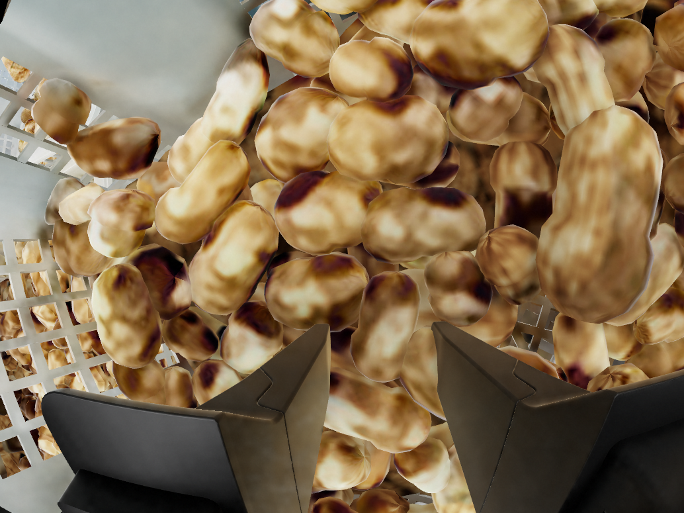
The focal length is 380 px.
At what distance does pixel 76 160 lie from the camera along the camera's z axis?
0.107 m

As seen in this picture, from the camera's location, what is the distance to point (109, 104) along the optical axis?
11.3 cm

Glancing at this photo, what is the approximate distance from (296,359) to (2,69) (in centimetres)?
78.2

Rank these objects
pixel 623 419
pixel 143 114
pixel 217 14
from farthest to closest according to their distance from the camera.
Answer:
1. pixel 143 114
2. pixel 217 14
3. pixel 623 419

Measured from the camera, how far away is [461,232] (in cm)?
10.2

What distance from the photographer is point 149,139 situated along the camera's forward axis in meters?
0.112

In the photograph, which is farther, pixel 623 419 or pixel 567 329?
pixel 567 329

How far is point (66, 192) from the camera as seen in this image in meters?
0.116

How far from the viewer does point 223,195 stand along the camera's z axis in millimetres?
115

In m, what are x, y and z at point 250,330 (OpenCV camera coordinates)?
(-0.033, 0.026, 0.130)

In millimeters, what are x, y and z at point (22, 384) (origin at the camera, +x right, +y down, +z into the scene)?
(-112, 45, 93)

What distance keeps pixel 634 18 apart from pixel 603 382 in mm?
140

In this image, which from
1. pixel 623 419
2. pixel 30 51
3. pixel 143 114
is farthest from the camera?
pixel 143 114

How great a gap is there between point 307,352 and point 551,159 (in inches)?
3.80

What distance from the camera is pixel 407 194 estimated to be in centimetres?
10.7

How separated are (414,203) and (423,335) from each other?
3.8 cm

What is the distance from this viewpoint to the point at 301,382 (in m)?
0.070

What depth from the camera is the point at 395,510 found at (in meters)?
0.126

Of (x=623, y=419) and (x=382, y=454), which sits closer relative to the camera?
(x=623, y=419)

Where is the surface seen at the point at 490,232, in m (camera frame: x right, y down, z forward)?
(0.043, -0.007, 0.102)

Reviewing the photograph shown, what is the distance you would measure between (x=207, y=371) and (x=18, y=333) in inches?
11.58

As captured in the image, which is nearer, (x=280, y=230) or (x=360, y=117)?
(x=360, y=117)

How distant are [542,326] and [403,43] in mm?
127
